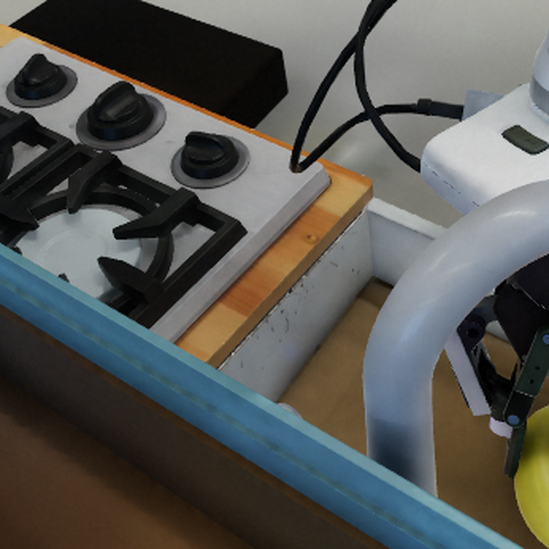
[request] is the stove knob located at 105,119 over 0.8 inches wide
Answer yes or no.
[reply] yes
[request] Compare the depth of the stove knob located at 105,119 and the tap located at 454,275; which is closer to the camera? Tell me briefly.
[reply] That's the tap.
